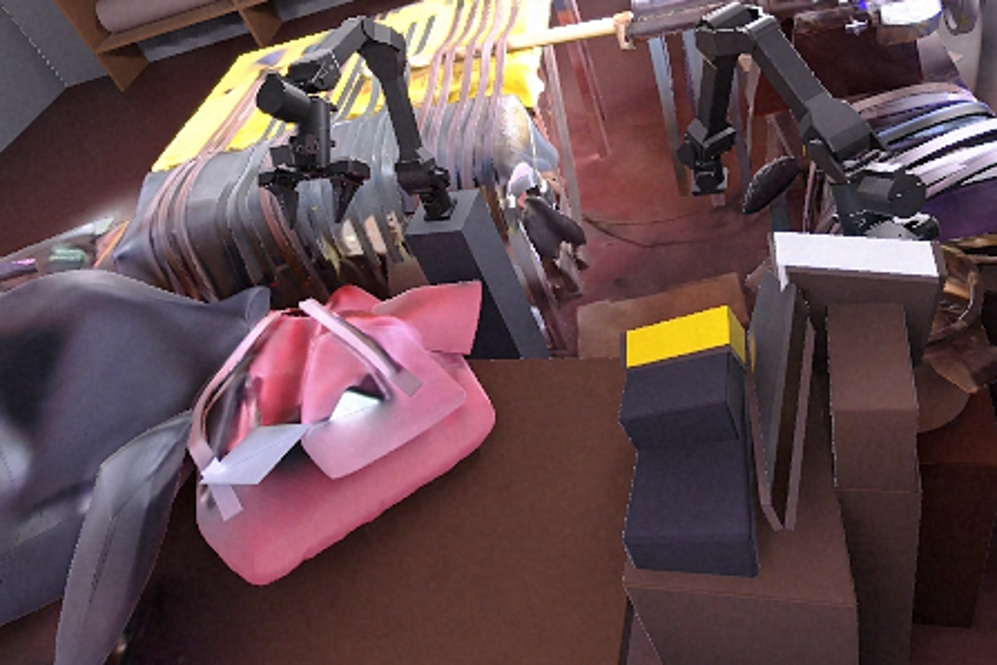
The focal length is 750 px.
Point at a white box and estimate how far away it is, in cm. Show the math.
Location: (922, 262)
Edge pixels: (776, 261), (931, 247)
Apparent size = sqrt((931 - 776)**2 + (261 - 247)**2) = 156 px
True size ~ 17.8 cm
Depth = focal length * true size / apparent size = 750 * 17.8 / 156 = 85.6 cm
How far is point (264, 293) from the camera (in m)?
1.56
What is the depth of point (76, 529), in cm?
120.2
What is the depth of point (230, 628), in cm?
113.8
